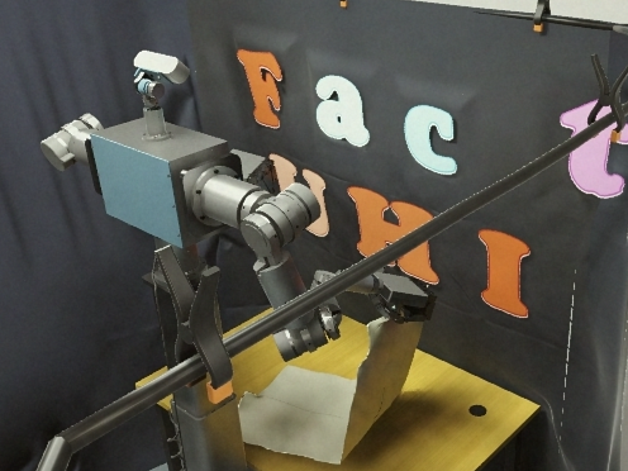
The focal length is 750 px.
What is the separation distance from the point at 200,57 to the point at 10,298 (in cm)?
108.6

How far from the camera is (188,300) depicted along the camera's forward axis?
23.87 inches

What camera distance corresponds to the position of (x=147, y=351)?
3182 millimetres

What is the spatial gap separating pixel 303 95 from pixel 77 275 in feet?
3.52

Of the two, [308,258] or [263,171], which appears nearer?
[263,171]

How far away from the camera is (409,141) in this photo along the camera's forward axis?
2215 millimetres

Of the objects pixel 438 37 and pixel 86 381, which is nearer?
pixel 438 37

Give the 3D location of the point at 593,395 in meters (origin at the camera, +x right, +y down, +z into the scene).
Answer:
(0.822, 0.473, 2.154)

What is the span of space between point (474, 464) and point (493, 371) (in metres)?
0.42

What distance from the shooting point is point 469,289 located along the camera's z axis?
2354mm

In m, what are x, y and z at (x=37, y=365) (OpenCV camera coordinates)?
(-0.998, 0.471, 2.825)

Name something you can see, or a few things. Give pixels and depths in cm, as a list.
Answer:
- wrinkled cloth (326, 434): 238.4 cm

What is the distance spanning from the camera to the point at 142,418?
3318 mm

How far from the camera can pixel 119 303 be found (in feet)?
9.79

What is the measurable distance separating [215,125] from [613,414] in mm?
1775

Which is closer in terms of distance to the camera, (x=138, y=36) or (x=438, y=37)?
(x=438, y=37)

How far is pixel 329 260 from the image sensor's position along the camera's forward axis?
2.88m

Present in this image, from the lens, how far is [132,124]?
6.326 ft
